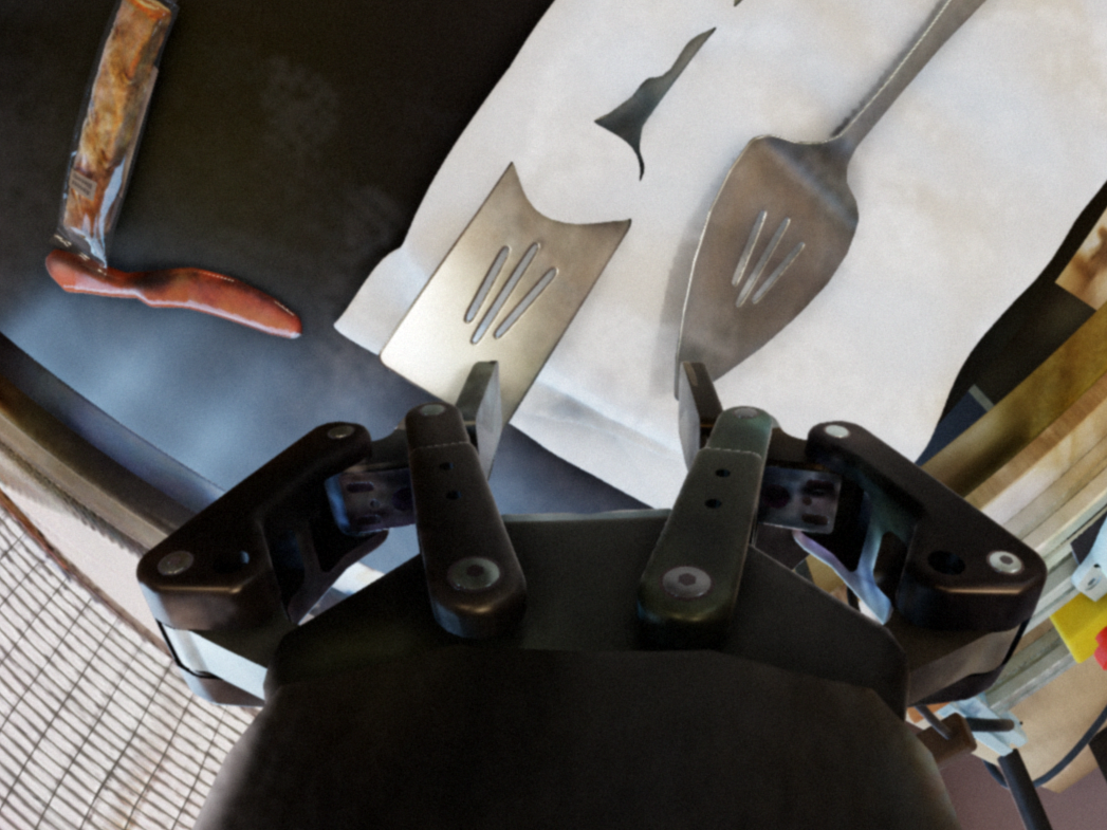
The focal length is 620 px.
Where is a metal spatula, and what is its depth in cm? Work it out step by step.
Pixel: (445, 299)
Opposite edges: (436, 399), (549, 218)
Size in the image = sqrt((549 - 436)^2 + (399 - 218)^2) = 213 px
Real size ≈ 7.8 cm
Distance from the camera = focal length * real size / size in the image = 620 * 7.8 / 213 = 22.7 cm
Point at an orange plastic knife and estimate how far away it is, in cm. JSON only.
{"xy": [219, 287], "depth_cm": 26.5}
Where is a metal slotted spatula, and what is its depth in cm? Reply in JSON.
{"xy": [805, 176], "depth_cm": 23.0}
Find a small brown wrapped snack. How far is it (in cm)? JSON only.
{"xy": [122, 86], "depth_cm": 20.3}
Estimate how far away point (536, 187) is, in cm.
22.4
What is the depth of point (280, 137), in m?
0.238
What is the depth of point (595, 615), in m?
0.073
